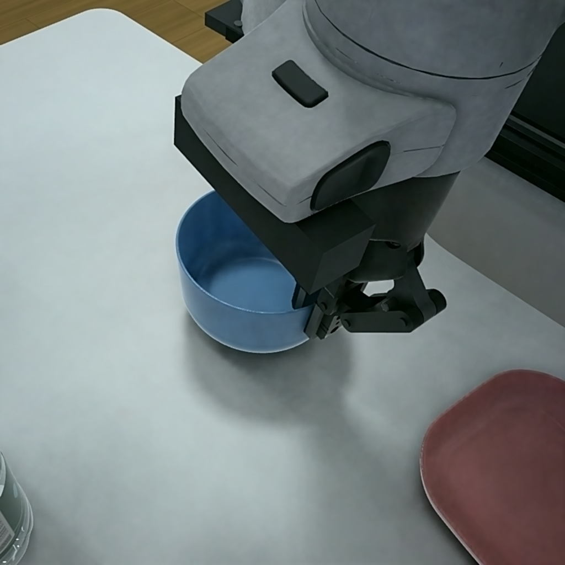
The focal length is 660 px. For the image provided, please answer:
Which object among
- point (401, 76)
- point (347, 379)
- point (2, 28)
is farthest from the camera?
point (2, 28)

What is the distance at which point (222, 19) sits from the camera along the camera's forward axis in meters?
0.601

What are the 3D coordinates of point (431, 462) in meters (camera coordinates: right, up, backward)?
(0.089, -0.108, -0.395)

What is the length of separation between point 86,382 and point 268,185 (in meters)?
0.255

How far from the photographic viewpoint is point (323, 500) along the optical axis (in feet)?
1.261

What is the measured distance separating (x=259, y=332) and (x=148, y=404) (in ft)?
0.279

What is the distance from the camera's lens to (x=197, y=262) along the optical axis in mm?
459

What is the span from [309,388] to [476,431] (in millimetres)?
109

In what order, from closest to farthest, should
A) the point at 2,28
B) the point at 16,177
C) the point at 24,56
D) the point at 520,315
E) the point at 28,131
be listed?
the point at 520,315, the point at 16,177, the point at 28,131, the point at 24,56, the point at 2,28

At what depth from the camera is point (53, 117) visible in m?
0.572

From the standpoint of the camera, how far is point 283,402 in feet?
1.385

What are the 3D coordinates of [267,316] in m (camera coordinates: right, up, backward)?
(-0.008, -0.020, -0.380)

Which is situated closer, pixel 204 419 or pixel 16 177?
pixel 204 419

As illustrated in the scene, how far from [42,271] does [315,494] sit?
24.5 centimetres

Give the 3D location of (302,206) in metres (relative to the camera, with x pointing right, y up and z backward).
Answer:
(0.007, 0.025, -0.218)

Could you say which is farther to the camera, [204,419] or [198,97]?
[204,419]

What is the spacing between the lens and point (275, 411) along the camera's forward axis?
41.7cm

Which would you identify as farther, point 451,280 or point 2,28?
point 2,28

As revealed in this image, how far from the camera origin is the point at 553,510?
39.1cm

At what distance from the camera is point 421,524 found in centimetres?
38.2

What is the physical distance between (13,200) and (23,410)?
0.183 meters

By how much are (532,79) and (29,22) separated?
1.751 m

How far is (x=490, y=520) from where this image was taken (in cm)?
38.3
